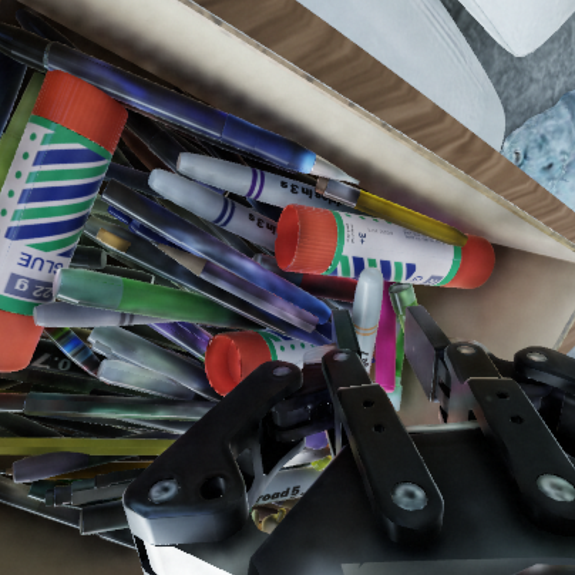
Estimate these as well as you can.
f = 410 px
Can you tell how much farther the camera is from the spot at pixel [447, 273] than from the glue stick located at [67, 184], in centimetres? Roughly is fine. Format: JSON -> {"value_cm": 4}
How far into the scene is the spot at pixel [19, 296], counting from the camera, in centimetres? Roughly is fine. Format: JSON -> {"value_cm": 14}
Quick one: depth of the spot at pixel [113, 347], in centimetres? Roughly is fine. Format: JSON -> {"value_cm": 17}
Say how far the spot at pixel [323, 6] is from the spot at pixel [96, 117]. Measure in centimetres. Roughly is fine. Format: JSON -> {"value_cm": 46}
Which of the spot at pixel [306, 426] and the spot at pixel [96, 117] is at the greater distance from the camera? Format: JSON -> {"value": "spot at pixel [96, 117]"}
